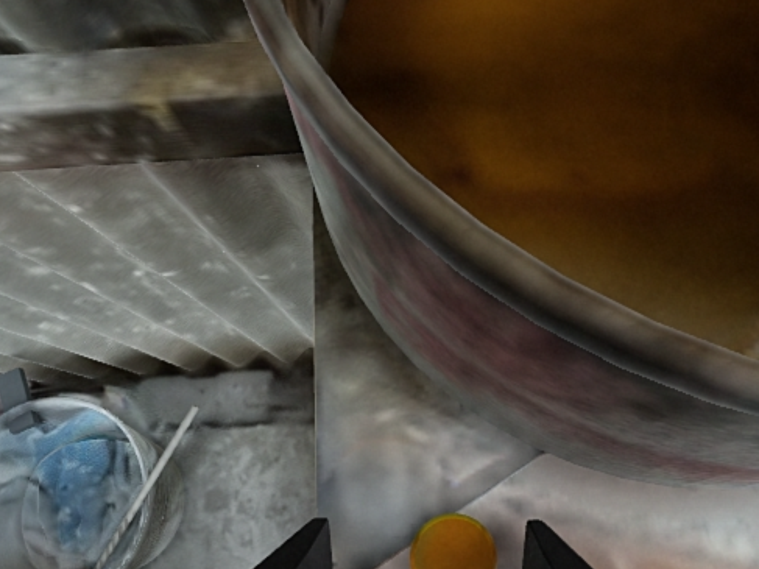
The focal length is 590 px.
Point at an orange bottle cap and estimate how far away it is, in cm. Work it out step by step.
Position in the image: (469, 565)
Edge pixels: (410, 559), (497, 559)
Span in pixels = 497 - 410 = 87 px
Real span ≈ 1.7 cm
Distance from the camera = focal length * real span / span in pixels = 590 * 1.7 / 87 = 11.5 cm
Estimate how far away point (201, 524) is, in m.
0.908
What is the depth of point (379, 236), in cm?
8.5
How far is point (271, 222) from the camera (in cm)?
48.6
